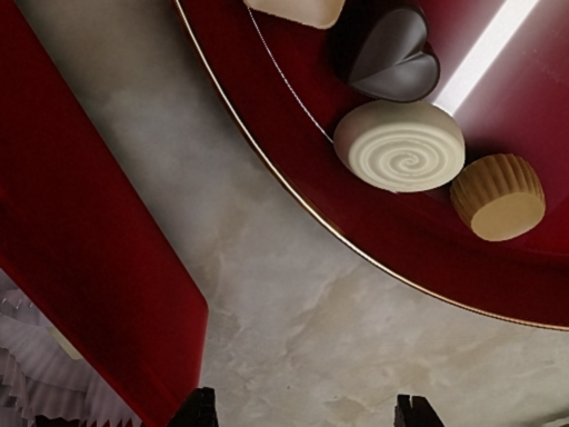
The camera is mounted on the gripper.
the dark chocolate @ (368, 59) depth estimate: 119 mm
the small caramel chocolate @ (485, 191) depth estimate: 137 mm
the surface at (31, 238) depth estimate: 103 mm
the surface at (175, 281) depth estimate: 162 mm
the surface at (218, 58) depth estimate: 110 mm
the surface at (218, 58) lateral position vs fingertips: Left 23 mm
